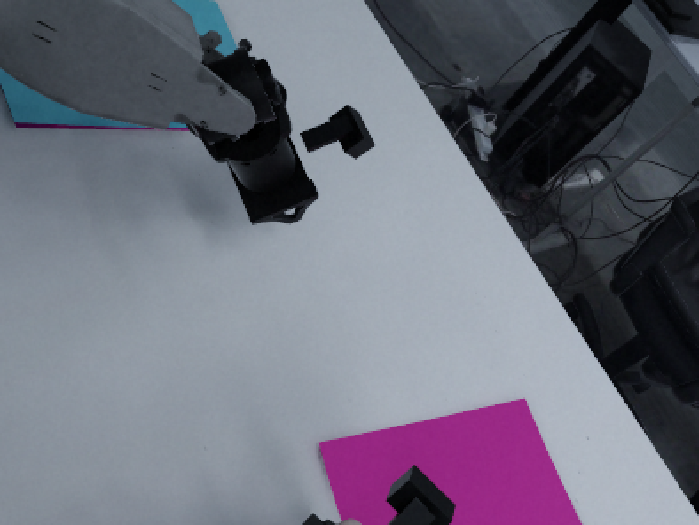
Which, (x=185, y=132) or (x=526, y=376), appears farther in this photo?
(x=526, y=376)

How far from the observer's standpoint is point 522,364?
3.110ft

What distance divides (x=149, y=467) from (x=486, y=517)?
13.86 inches

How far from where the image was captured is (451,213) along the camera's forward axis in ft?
3.460

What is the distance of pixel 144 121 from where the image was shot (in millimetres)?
568

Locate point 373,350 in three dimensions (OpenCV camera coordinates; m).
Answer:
(0.027, 0.097, 0.834)

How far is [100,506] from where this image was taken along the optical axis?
0.603 m

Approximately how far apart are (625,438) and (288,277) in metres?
0.505

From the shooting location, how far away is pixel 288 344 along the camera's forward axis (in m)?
0.780

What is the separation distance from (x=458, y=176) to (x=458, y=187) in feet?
0.079

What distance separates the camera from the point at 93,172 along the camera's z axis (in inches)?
30.81

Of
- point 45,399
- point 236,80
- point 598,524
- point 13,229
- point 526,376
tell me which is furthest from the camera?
point 526,376

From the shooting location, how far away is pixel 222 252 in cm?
80.7

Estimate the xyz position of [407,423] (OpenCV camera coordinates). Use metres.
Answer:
(0.062, 0.172, 0.799)

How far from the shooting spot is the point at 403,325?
2.886 ft

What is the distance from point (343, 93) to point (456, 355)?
42.6cm

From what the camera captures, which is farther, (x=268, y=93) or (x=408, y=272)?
(x=408, y=272)

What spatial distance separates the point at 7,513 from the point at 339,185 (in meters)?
0.536

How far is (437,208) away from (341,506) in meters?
0.475

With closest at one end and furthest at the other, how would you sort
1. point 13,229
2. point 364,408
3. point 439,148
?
1. point 13,229
2. point 364,408
3. point 439,148

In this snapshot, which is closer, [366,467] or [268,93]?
[268,93]

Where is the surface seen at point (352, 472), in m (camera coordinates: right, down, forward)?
(0.003, 0.203, 0.728)

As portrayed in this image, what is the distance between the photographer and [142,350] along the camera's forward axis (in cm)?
69.7
